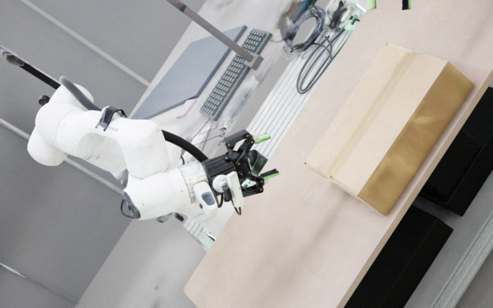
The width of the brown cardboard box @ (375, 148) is 0.36 metres.
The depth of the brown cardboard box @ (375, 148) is 1.83 metres.
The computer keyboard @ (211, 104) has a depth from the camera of 2.91 metres.
